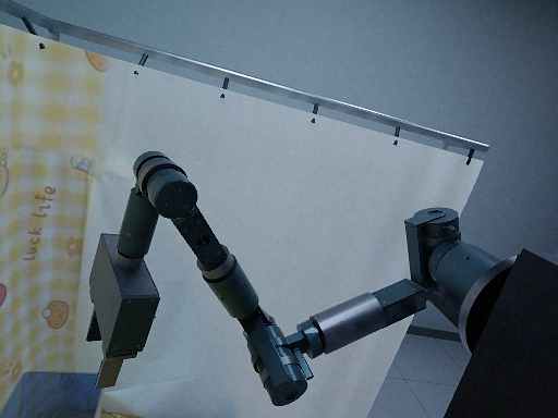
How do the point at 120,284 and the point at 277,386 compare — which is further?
the point at 277,386

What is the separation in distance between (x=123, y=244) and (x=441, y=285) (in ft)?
1.574

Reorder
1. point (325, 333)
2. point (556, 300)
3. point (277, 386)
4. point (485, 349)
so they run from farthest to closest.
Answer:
point (325, 333)
point (277, 386)
point (485, 349)
point (556, 300)

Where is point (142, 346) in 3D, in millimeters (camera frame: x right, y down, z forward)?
(-169, 171, 444)

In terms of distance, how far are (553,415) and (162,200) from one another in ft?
1.386

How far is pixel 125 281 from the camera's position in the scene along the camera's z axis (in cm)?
42.8

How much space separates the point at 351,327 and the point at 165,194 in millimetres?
386

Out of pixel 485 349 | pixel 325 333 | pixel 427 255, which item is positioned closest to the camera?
pixel 485 349

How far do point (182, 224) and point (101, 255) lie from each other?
150 millimetres

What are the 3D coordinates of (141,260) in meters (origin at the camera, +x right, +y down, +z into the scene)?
(-0.177, 0.066, 0.461)

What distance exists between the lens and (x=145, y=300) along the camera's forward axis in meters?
0.416

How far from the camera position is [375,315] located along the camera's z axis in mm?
600

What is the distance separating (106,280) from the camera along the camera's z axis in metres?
0.458

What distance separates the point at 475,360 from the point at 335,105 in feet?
1.459

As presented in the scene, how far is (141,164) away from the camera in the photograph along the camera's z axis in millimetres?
411

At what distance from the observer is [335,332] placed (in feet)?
1.899

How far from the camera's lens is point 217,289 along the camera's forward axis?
0.495 metres

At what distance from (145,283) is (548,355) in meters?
0.437

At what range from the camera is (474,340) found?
0.463 metres

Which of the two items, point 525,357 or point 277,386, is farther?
point 277,386

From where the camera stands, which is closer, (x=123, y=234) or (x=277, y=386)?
(x=123, y=234)

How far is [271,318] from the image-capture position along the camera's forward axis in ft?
2.028

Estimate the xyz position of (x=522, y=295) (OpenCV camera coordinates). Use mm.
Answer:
(263, 94, 387)
